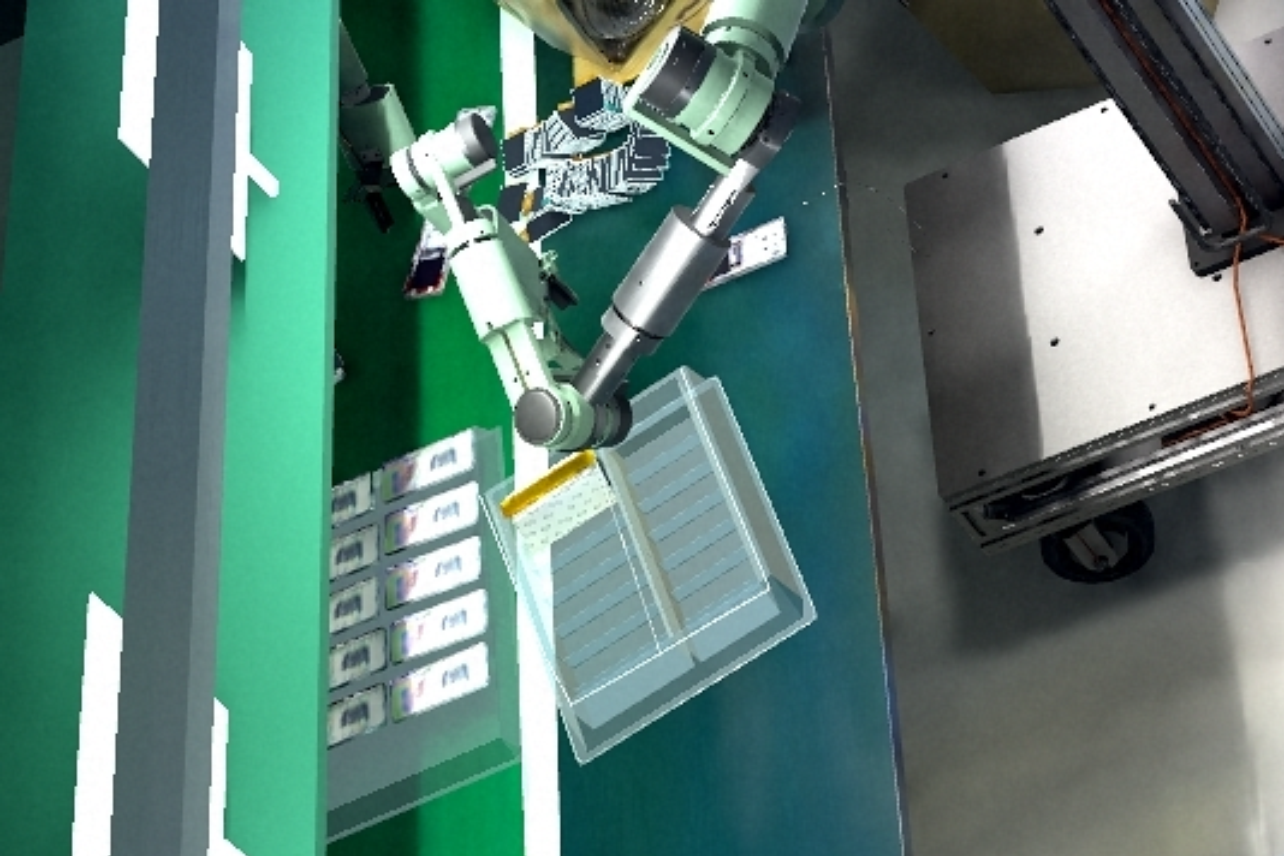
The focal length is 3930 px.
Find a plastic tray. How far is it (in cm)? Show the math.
Pixel: (679, 554)
Edges: (524, 610), (771, 507)
Size in the image = √((771 − 524)² + (610 − 507)²) = 268 px
Actual size ≈ 30.3 cm
Depth = focal length × actual size ÷ size in the image = 3930 × 30.3 ÷ 268 = 444.3 cm
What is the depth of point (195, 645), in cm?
318.3
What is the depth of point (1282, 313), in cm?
468.4
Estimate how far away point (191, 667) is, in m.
3.163
